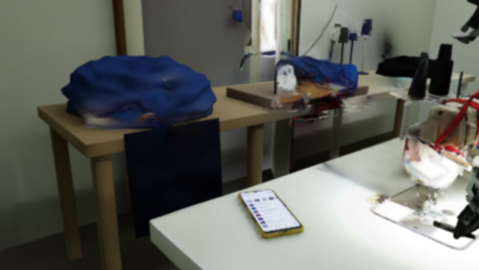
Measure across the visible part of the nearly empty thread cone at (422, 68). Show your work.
Actual size ~ 12.8 cm
Edge pixels: (415, 98), (427, 52)
Size in pixels = sqrt((427 - 415)**2 + (98 - 52)**2) = 48 px
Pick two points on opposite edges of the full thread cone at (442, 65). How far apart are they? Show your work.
Actual size ~ 14.6 cm
Edge pixels: (438, 94), (446, 43)
Size in pixels = sqrt((446 - 438)**2 + (94 - 43)**2) = 52 px
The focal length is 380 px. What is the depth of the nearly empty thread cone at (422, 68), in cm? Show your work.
Distance from the camera = focal length * actual size / size in pixels = 380 * 12.8 / 48 = 101.3 cm
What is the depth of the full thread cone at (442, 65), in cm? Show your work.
Distance from the camera = focal length * actual size / size in pixels = 380 * 14.6 / 52 = 106.7 cm
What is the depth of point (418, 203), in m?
0.79
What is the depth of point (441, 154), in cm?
63.6
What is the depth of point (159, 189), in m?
1.31
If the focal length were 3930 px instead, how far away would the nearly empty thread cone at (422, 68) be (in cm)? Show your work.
Distance from the camera = focal length * actual size / size in pixels = 3930 * 12.8 / 48 = 1048.0 cm
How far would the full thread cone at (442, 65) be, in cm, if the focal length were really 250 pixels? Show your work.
Distance from the camera = focal length * actual size / size in pixels = 250 * 14.6 / 52 = 70.2 cm
